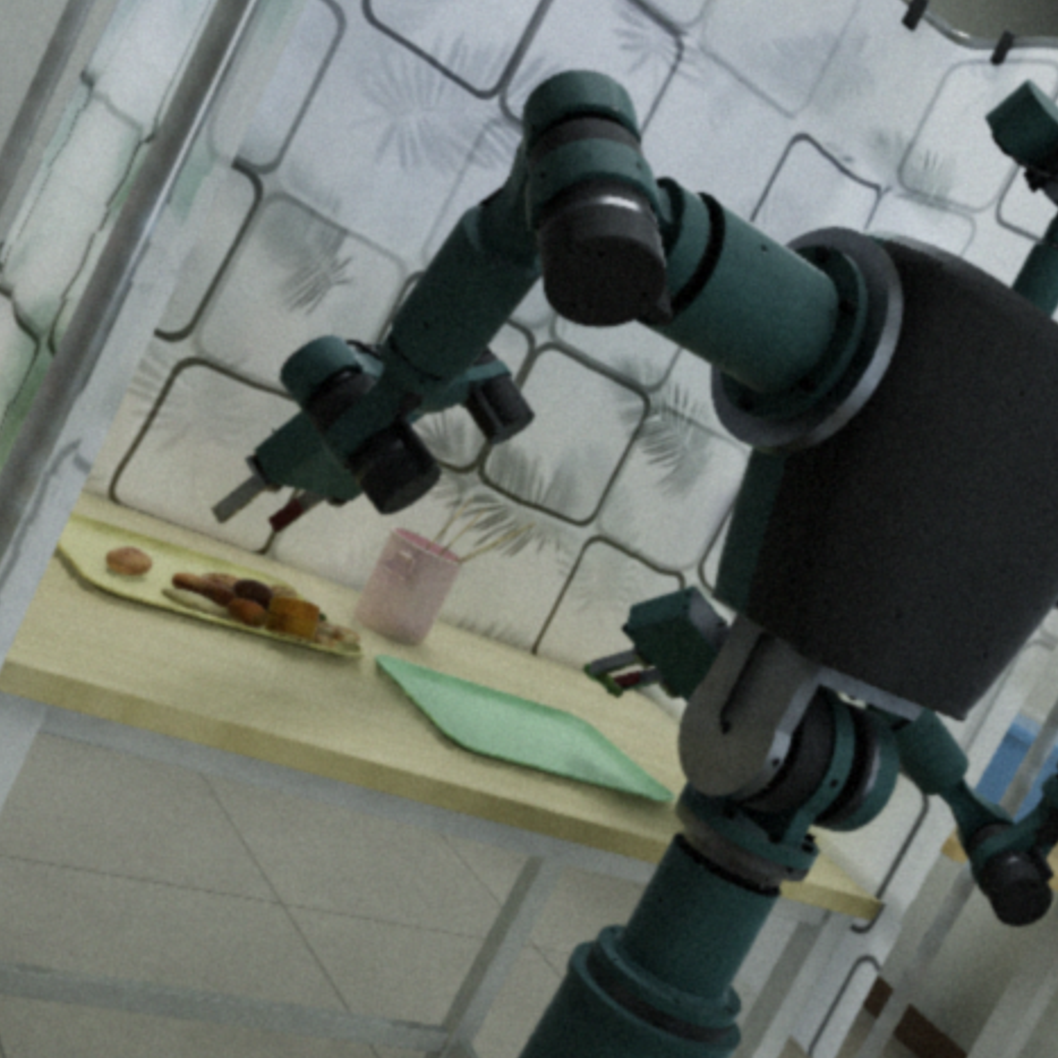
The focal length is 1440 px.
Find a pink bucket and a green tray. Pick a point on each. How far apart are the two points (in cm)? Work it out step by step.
Pink bucket: at (402, 615), depth ≈ 163.1 cm
Green tray: at (506, 730), depth ≈ 151.8 cm
Offset in the image plane ≈ 18.2 cm
Depth offset = 163.1 - 151.8 = 11.3 cm
Total distance = √(offset in the image plane² + depth offset²) = √(18.2² + 11.3²) = 21.4 cm
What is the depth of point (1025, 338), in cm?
102.5
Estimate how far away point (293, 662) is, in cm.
137.5
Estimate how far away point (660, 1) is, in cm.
173.4
